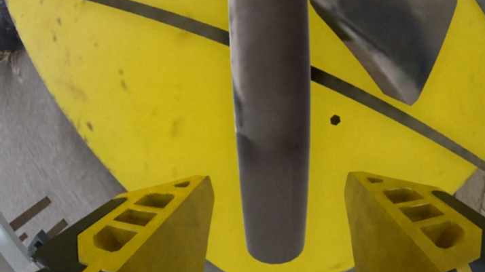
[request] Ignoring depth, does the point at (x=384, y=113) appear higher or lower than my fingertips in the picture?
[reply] The point at (x=384, y=113) is higher in the picture.
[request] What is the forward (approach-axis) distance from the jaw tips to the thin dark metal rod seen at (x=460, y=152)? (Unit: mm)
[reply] 24 mm from the fingertips.
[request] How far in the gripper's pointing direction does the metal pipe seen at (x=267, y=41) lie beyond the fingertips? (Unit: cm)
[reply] Approx. 0.6 cm.
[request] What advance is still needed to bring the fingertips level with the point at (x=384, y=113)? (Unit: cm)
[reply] 2.8 cm along the approach axis.
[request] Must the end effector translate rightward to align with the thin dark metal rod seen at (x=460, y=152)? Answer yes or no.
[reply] yes
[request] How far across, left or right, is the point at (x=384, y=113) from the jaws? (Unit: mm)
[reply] 52 mm to the right, roughly.
